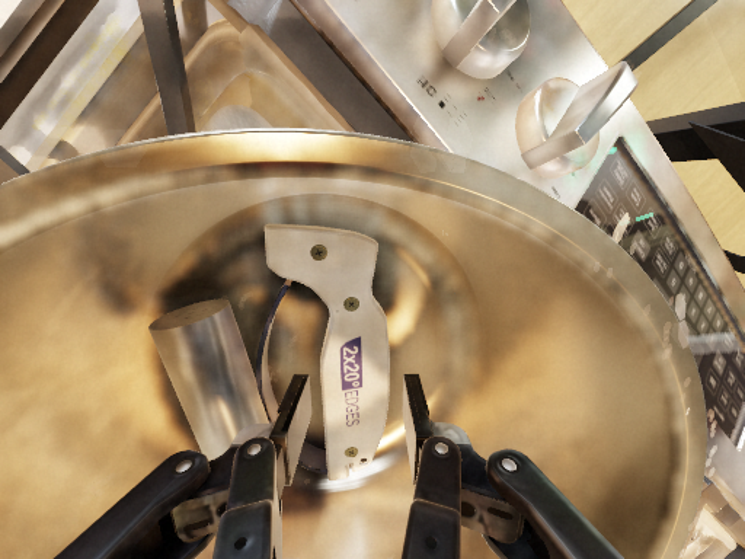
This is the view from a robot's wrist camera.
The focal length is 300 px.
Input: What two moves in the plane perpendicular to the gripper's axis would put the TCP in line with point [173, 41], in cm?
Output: Left: 7.1cm, up: 14.7cm.
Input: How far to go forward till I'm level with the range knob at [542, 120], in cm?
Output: Roughly 5.1cm.
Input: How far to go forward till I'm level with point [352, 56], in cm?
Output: Roughly 5.2cm.
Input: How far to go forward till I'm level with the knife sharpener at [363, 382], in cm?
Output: Roughly 0.9cm.
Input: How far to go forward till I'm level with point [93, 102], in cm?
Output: Roughly 5.0cm.
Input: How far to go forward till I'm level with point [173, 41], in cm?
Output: Roughly 1.8cm.
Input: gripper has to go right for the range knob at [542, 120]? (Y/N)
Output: Y.
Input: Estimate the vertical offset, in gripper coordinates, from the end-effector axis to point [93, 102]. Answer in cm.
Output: Up: 13.4cm.
